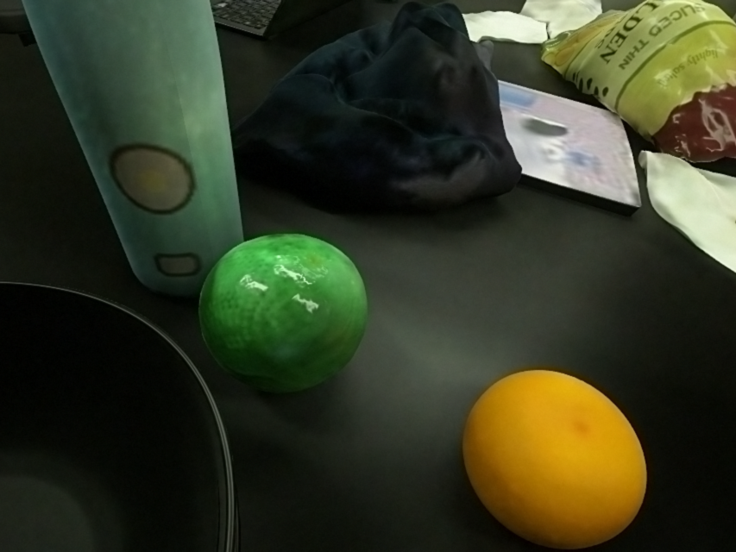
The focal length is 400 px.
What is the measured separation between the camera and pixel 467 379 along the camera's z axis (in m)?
0.240

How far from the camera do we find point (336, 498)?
0.623ft

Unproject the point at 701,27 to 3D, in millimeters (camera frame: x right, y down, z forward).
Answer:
(358, -266, 423)

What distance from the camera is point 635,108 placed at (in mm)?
464

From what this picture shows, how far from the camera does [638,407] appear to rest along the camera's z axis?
0.241 m

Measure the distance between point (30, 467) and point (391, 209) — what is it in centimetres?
25.9

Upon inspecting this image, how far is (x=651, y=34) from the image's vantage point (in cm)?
44.5

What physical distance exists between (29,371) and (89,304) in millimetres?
47

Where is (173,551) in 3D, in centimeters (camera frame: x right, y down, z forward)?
(-6.3, 8.9, 13.2)

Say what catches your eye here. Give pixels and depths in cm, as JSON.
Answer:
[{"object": "orange fruit", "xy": [515, 465], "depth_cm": 16.1}, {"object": "green ball", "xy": [250, 326], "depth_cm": 16.8}, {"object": "dark blue cloth", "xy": [374, 84], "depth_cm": 29.7}]

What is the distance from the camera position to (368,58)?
32.0 centimetres

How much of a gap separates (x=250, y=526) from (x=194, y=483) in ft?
0.200

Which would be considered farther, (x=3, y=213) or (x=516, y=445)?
(x=3, y=213)

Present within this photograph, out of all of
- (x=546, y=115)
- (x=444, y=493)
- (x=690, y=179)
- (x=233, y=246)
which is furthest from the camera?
(x=546, y=115)

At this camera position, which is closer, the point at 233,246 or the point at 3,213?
the point at 233,246

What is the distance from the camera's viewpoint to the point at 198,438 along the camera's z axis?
133 millimetres

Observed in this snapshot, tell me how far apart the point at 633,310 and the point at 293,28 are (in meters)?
0.577

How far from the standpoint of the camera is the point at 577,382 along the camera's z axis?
186mm
